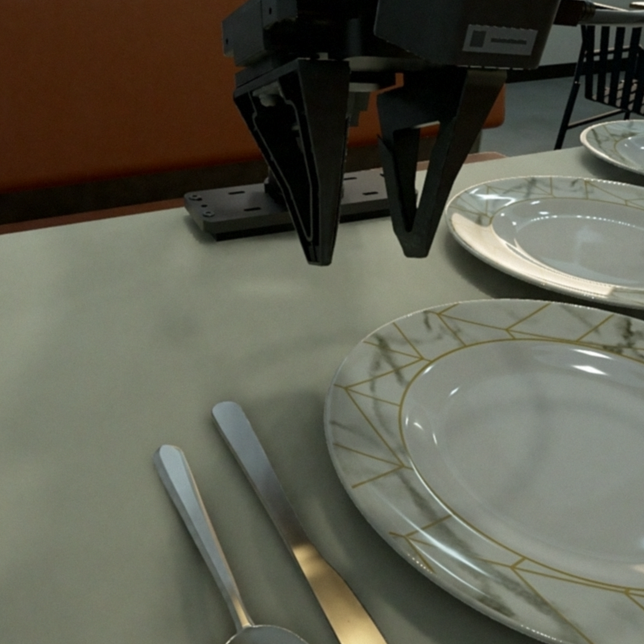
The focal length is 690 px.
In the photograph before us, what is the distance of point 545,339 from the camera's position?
41.9cm

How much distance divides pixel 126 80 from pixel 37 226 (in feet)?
1.071

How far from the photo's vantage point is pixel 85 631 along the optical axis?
256 millimetres

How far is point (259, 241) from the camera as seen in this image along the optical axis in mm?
557

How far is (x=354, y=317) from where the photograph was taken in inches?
18.13

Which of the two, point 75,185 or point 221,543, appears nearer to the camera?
point 221,543

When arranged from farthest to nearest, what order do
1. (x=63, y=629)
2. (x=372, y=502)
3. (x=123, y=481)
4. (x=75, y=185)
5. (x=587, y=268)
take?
(x=75, y=185)
(x=587, y=268)
(x=123, y=481)
(x=372, y=502)
(x=63, y=629)

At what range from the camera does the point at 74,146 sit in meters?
1.289

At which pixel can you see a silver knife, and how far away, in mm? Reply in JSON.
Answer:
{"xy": [361, 630], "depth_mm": 260}

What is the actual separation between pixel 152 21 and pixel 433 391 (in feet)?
3.814

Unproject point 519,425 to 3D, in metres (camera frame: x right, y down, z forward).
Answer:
(0.102, 0.054, 0.362)

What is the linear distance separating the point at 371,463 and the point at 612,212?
1.369 feet

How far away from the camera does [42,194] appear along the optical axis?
1374 millimetres

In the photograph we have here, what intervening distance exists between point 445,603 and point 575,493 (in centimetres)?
8.9

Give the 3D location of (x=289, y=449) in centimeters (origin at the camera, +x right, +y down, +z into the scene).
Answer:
(-1.6, 6.4, 34.6)

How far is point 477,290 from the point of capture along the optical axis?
502mm

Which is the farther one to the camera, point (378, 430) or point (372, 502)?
point (378, 430)

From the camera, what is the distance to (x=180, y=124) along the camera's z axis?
137.4 centimetres
